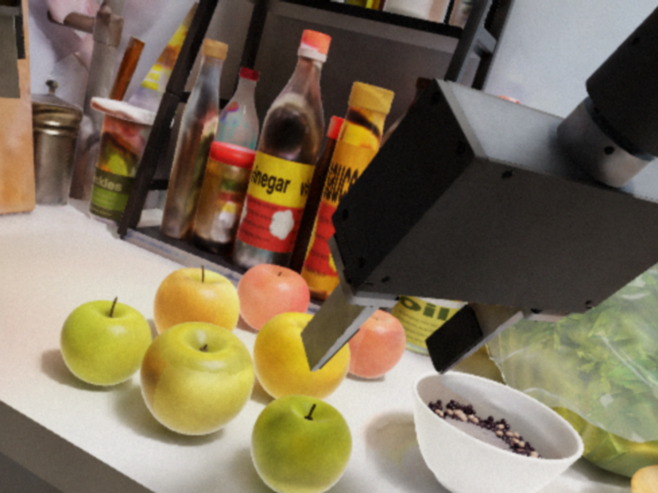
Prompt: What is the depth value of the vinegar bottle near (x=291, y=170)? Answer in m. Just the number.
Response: 0.768

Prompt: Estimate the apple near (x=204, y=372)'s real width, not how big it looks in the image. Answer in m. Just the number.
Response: 0.077

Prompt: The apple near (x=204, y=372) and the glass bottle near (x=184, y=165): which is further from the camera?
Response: glass bottle

